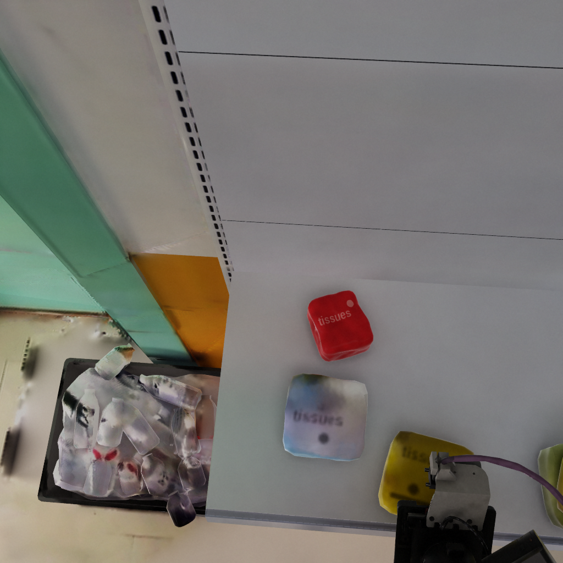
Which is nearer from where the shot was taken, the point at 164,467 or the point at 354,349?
the point at 354,349

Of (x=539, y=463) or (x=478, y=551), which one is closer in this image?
(x=478, y=551)

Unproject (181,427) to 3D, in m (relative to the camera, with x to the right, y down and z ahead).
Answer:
(-0.260, 0.380, 1.661)

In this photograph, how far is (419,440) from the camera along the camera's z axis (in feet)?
2.656

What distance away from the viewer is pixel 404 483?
79.0 centimetres

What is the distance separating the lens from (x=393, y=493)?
2.582 feet

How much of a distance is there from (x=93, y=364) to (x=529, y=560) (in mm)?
1487

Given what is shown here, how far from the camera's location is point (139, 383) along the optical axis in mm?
1720

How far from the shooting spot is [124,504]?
1.687 meters

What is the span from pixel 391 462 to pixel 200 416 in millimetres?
959

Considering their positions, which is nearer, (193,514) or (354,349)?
(354,349)

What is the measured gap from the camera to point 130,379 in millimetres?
1782

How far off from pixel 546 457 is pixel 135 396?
3.909 ft

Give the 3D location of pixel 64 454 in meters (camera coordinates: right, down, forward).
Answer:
(-0.574, 0.457, 1.688)

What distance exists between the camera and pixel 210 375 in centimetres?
179.7

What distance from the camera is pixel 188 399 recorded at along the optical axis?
5.529 feet

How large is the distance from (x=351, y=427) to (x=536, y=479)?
0.248m
